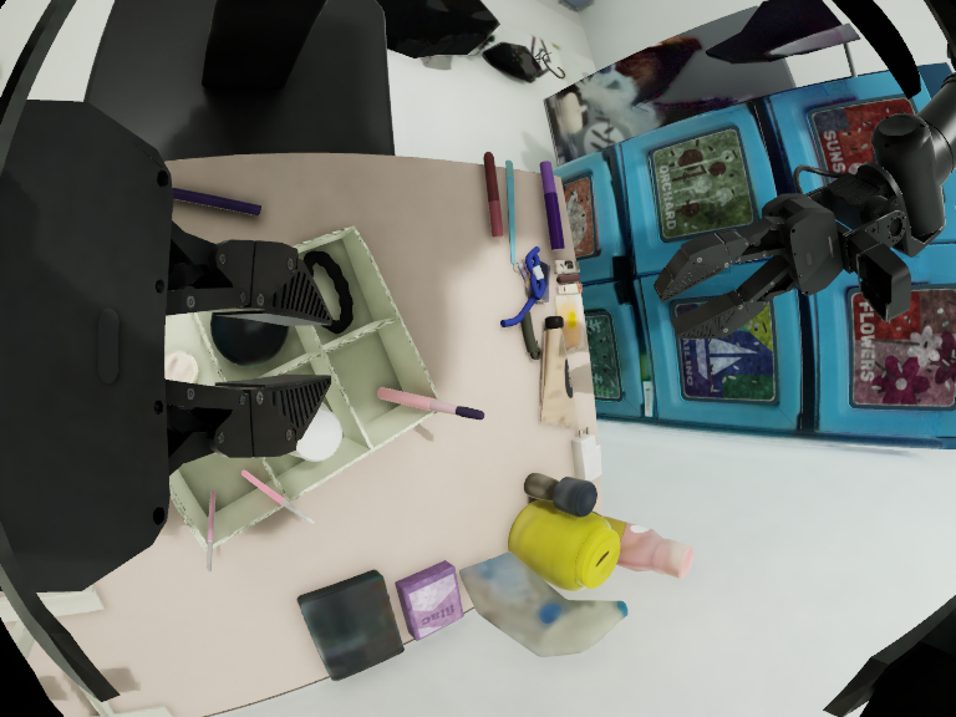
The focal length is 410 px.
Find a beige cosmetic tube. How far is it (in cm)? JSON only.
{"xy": [550, 412], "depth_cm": 49.7}
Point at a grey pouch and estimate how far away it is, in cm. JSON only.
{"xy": [554, 625], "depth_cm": 34.2}
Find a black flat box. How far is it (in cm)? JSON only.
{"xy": [341, 641], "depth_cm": 31.6}
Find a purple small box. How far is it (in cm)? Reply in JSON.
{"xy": [435, 586], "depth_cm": 37.8}
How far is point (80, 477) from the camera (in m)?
0.042
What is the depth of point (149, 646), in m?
0.214
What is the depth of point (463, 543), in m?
0.426
